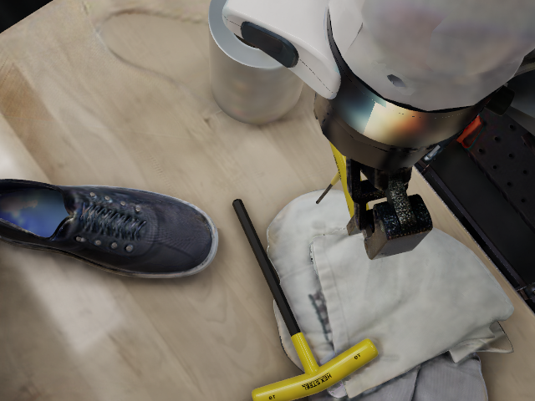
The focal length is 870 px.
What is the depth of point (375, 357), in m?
0.85
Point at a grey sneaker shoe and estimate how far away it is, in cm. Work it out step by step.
Location: (38, 209)
Edges: (101, 269), (112, 186)
Apparent span = sqrt((112 - 101)^2 + (269 - 186)^2) = 84 px
Actual span ≈ 8.4 cm
Distance from the camera = focal length * actual span / apparent span = 870 * 8.4 / 84 = 87.0 cm
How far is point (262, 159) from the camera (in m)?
0.92
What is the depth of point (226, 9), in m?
0.40
